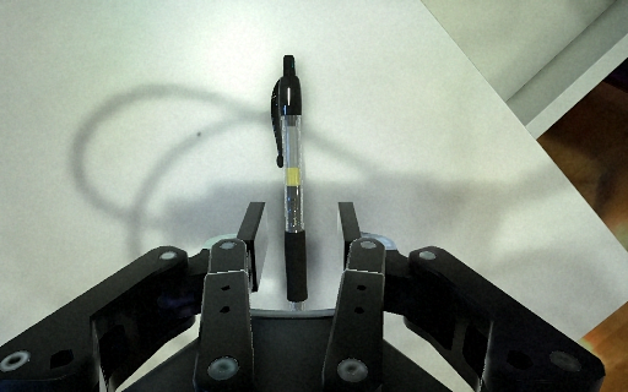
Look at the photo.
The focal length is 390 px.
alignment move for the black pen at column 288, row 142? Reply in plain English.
7 millimeters to the left and 29 millimeters up in the gripper's frame.
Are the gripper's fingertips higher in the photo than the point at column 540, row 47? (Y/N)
N.
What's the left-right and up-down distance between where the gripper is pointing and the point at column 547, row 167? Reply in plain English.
Go 131 millimeters to the right and 13 millimeters up.
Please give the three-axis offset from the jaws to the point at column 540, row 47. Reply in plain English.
Looks like 200 millimeters to the right, 69 millimeters up and 200 millimeters forward.
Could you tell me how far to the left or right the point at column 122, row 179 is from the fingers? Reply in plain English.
96 millimeters to the left to line up with the point at column 122, row 179.
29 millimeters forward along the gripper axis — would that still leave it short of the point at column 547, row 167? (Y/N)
Y
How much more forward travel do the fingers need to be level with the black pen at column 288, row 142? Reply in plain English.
Around 31 millimeters to go.
